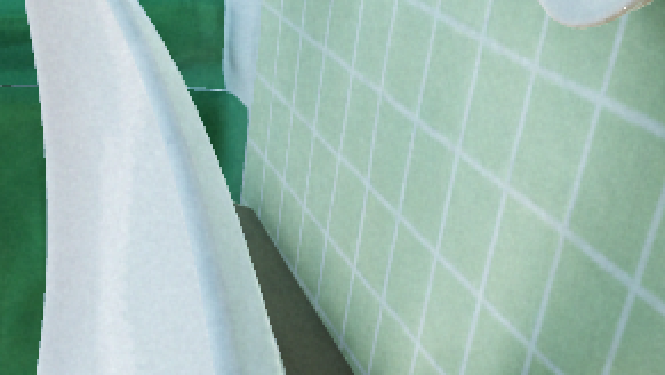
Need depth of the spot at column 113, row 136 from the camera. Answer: Approximately 9.5 inches.
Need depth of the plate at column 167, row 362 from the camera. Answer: Approximately 7.9 inches.
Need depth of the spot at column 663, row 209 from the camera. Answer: Approximately 10.8 inches.
